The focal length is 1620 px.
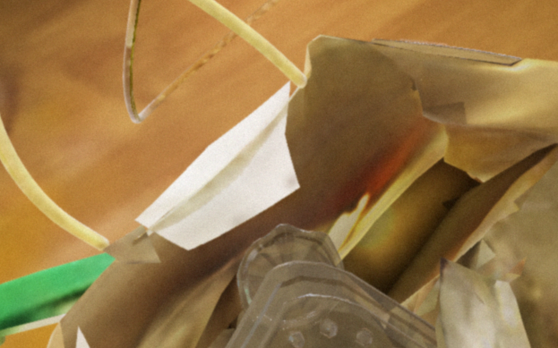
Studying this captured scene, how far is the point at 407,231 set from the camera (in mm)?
714

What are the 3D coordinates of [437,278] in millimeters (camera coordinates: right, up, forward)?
(57, -38, 588)

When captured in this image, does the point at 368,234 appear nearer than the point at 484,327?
No

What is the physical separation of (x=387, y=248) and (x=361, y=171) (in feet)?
0.311

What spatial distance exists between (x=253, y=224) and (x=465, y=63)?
0.113 metres

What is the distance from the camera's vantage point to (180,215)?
467mm

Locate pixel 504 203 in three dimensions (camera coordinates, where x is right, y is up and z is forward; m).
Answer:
(0.086, -0.011, 0.615)

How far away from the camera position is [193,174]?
47.6 centimetres

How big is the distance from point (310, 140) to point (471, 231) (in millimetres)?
115

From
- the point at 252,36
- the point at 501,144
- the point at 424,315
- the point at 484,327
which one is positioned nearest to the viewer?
the point at 252,36

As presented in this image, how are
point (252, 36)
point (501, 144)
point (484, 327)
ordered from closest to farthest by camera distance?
1. point (252, 36)
2. point (484, 327)
3. point (501, 144)

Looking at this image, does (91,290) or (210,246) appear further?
(210,246)

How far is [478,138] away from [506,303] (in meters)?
0.119

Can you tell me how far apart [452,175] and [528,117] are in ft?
0.495

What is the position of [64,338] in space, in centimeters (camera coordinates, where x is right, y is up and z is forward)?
(-6.9, -5.3, 52.4)

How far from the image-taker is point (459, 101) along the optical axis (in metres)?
0.554

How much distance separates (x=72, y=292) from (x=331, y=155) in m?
0.259

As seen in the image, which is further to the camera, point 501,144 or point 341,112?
point 501,144

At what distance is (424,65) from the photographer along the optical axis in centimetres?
52.2

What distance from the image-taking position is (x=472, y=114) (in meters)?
0.566

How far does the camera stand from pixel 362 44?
1.648ft

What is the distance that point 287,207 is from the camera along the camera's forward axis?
59.1 cm

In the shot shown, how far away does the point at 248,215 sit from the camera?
18.14 inches
